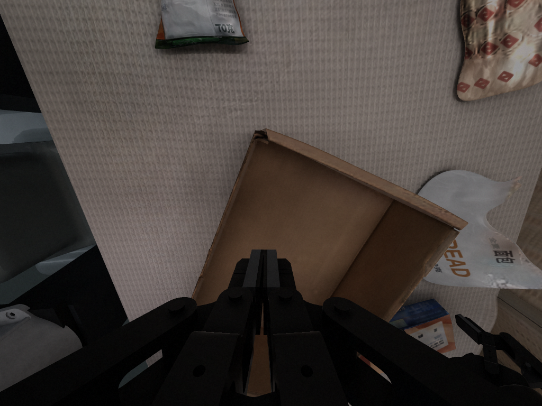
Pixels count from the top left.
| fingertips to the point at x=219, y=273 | 29 cm |
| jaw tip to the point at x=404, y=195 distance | 18 cm |
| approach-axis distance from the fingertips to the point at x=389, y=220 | 21 cm |
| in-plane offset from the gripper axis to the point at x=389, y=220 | Right 19 cm, down 4 cm |
